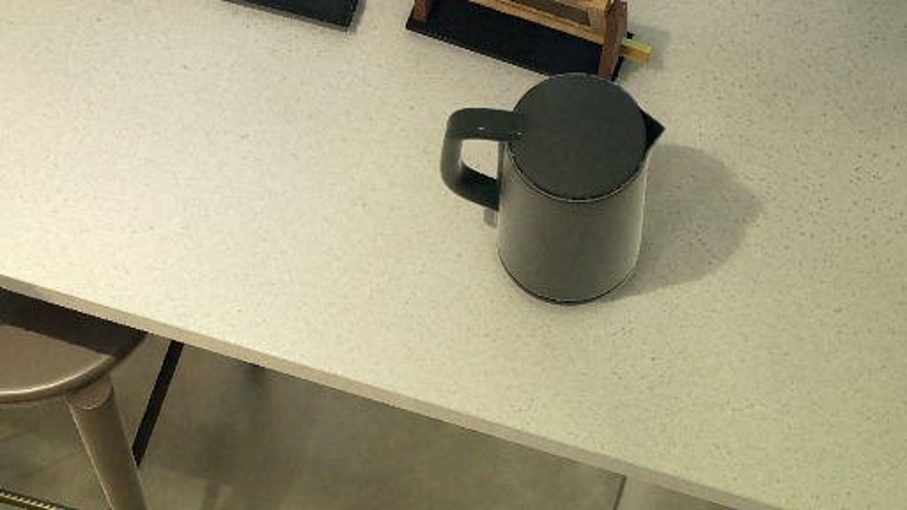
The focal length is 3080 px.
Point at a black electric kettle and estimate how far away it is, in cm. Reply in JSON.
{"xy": [587, 222], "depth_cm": 276.2}
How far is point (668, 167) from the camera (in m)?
2.996
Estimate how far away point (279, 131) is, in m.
3.009
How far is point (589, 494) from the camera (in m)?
3.722
